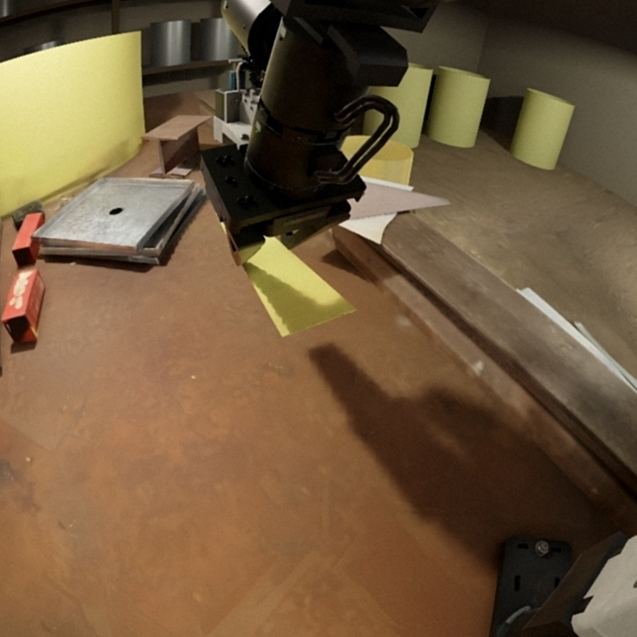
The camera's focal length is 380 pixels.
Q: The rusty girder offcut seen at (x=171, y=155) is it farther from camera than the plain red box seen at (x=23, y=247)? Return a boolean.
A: True
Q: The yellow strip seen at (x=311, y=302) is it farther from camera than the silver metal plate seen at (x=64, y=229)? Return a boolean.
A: False
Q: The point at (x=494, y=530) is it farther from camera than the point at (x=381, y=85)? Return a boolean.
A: True
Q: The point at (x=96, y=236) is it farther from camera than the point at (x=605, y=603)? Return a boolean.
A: True
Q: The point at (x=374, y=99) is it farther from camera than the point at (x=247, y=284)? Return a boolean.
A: False
